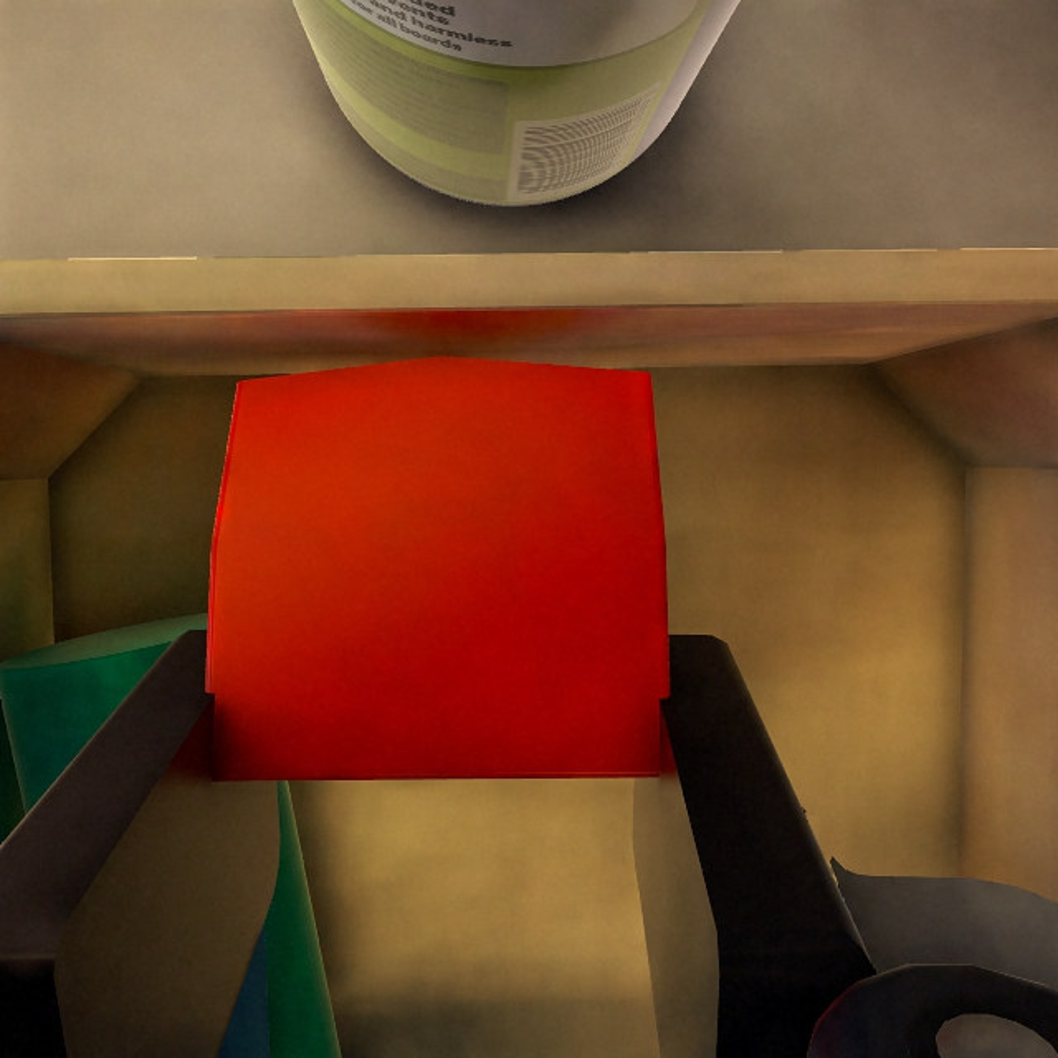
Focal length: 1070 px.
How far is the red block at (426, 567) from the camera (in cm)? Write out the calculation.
True size ≈ 2.9 cm
Edge pixels: (210, 569), (666, 565)
Size in the image = √((666 - 210)² + (569 - 565)²) = 456 px
Depth = focal length · true size / size in the image = 1070 · 2.9 / 456 = 6.8 cm
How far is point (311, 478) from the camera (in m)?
0.07
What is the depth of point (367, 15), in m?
0.09
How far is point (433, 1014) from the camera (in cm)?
14.6
